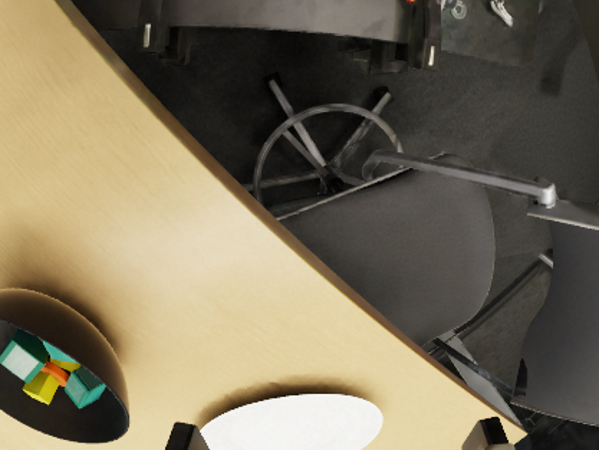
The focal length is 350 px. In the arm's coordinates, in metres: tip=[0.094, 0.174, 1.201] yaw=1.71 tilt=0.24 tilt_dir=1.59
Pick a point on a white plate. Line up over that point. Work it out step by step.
White plate: pixel (267, 430)
Where the gripper would land: (246, 79)
Error right in the image ≈ -0.037 m, ignoring height (the point only appears right of the landing spot because of the viewpoint)
Error up in the image ≈ -0.295 m
Image right, in the arm's axes = (cos(yaw), sin(yaw)) = (cos(1.71), sin(1.71)) = (-0.139, 0.990)
Image up, in the arm's axes = (-sin(yaw), cos(yaw)) = (-0.990, -0.139)
Move = error right × image right + error up × image up = -0.037 × (-0.139, 0.990) + (-0.295) × (-0.990, -0.139) = (0.297, 0.004) m
Goal = tip + move = (0.094, 0.174) + (0.297, 0.004) = (0.391, 0.178) m
Distance to move = √(0.297² + 0.004²) = 0.297 m
Lined up to begin with (within 0.02 m)? 0.297 ≥ 0.02, so no
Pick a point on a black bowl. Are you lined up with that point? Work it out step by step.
Black bowl: pixel (98, 424)
Where the gripper would land: (246, 79)
Error right in the image ≈ -0.197 m
Error up in the image ≈ -0.187 m
Image right, in the arm's axes = (cos(yaw), sin(yaw)) = (cos(1.71), sin(1.71)) = (-0.139, 0.990)
Image up, in the arm's axes = (-sin(yaw), cos(yaw)) = (-0.990, -0.139)
Move = error right × image right + error up × image up = -0.197 × (-0.139, 0.990) + (-0.187) × (-0.990, -0.139) = (0.213, -0.169) m
Goal = tip + move = (0.094, 0.174) + (0.213, -0.169) = (0.307, 0.005) m
Distance to move = √(0.213² + (-0.169)²) = 0.272 m
Lined up (within 0.02 m)? 0.272 ≥ 0.02, so no
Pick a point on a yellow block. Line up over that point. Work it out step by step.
Yellow block: pixel (43, 380)
Where the gripper would land: (246, 79)
Error right in the image ≈ -0.240 m
Error up in the image ≈ -0.140 m
Image right, in the arm's axes = (cos(yaw), sin(yaw)) = (cos(1.71), sin(1.71)) = (-0.139, 0.990)
Image up, in the arm's axes = (-sin(yaw), cos(yaw)) = (-0.990, -0.139)
Move = error right × image right + error up × image up = -0.240 × (-0.139, 0.990) + (-0.140) × (-0.990, -0.139) = (0.172, -0.218) m
Goal = tip + move = (0.094, 0.174) + (0.172, -0.218) = (0.266, -0.044) m
Distance to move = √(0.172² + (-0.218)²) = 0.278 m
Lined up to begin with (within 0.02 m)? 0.278 ≥ 0.02, so no
